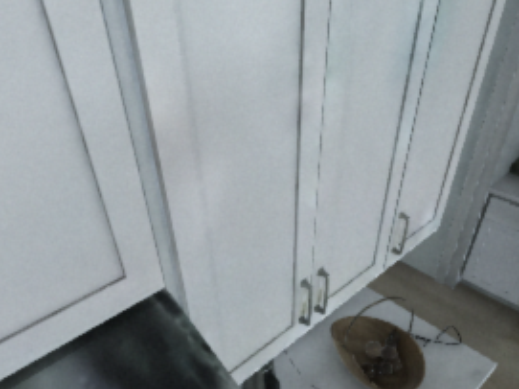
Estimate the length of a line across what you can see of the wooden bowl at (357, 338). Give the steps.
Actual size ≈ 29.3 cm
Edges: (346, 369), (413, 337)
Apparent size = √((413 − 346)² + (369 − 337)²) = 74 px
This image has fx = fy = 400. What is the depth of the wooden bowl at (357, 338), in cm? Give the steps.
Depth = focal length × actual size / apparent size = 400 × 29.3 / 74 = 158.4 cm
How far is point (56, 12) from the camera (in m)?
0.41
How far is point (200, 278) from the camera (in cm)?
73.5
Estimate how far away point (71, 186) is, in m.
0.51
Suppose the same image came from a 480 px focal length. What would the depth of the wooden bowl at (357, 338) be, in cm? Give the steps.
Depth = focal length × actual size / apparent size = 480 × 29.3 / 74 = 190.1 cm
